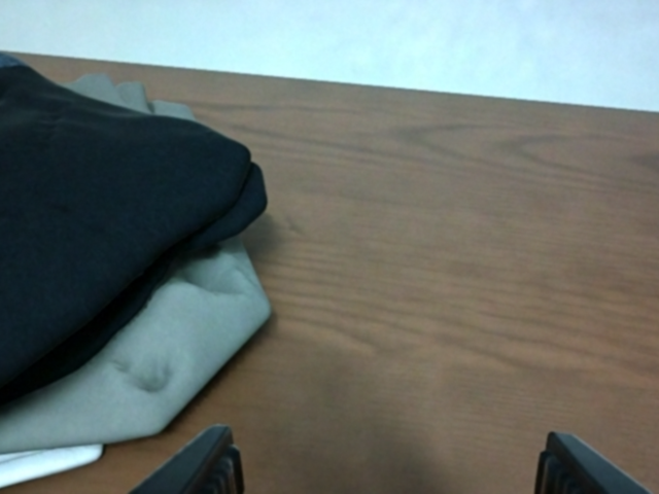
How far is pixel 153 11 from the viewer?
593 millimetres

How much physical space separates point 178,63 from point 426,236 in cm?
35.8

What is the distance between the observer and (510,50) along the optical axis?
56.1 centimetres

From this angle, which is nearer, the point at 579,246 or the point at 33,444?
the point at 33,444

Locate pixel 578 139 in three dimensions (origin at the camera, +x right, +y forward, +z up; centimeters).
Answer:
(21.8, 51.9, 9.4)

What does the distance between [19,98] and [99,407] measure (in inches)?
6.83

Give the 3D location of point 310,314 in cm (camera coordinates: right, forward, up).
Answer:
(-1.0, 33.7, -3.8)

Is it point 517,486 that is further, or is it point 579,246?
point 579,246

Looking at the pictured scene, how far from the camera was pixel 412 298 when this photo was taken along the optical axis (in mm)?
349

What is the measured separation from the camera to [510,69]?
22.49 inches

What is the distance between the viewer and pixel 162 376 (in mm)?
269

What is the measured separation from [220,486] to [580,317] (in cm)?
30.3

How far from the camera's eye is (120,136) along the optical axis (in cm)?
30.3

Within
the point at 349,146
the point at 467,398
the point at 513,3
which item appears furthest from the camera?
the point at 513,3

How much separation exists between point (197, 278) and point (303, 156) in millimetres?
190

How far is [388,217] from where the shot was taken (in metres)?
0.41

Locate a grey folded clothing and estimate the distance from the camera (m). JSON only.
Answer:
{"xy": [161, 350], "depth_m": 0.268}

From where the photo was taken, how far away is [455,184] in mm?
453
